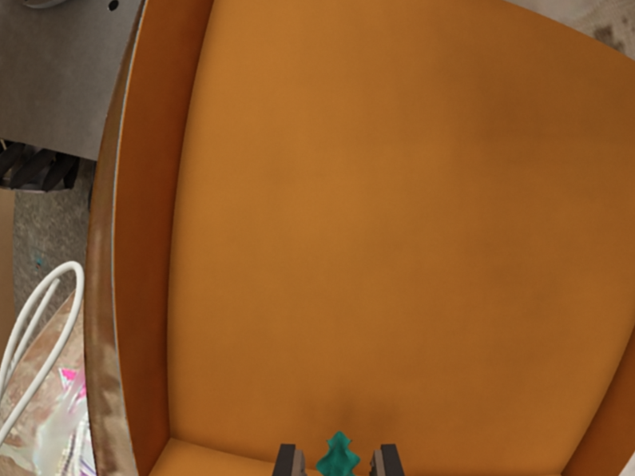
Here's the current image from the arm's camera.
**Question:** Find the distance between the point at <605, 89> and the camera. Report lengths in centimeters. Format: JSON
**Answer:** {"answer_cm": 9.8}

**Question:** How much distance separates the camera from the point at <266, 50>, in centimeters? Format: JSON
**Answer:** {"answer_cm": 10.5}

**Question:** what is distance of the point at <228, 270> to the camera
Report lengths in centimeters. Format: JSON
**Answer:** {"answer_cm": 11.9}

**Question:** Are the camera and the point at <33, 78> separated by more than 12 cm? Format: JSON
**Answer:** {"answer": true}

